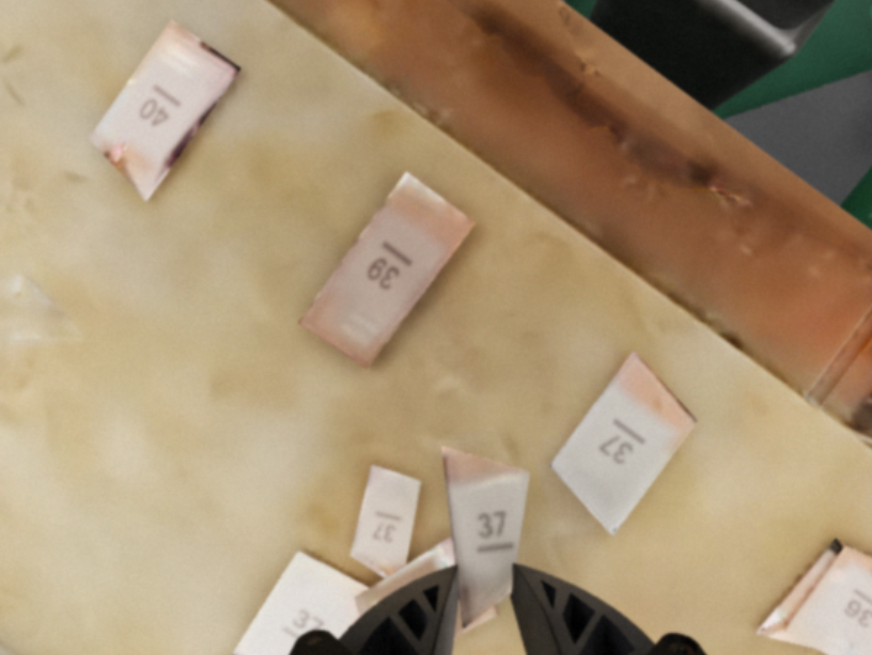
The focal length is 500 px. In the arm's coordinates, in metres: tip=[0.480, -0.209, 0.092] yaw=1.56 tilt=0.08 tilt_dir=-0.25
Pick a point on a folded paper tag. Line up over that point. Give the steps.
Folded paper tag: at (856, 590)
Where the gripper would land: (484, 507)
Error right in the picture: about 0.135 m
Error up in the picture: about -0.026 m
Picture right, in the arm's axes = (cos(yaw), sin(yaw)) = (cos(1.56), sin(1.56)) = (0.011, 1.000)
Picture up, in the arm's axes = (-sin(yaw), cos(yaw)) = (-1.000, 0.011)
Move = error right * picture right + error up * picture up = 0.135 * (0.011, 1.000) + (-0.026) * (-1.000, 0.011) = (0.027, 0.135) m
Target = tip + move = (0.480, -0.209) + (0.027, 0.135) = (0.507, -0.074) m
Distance to move = sqrt(0.027^2 + 0.135^2) = 0.138 m
Already lined up (within 0.02 m)? 0.138 >= 0.02, so no
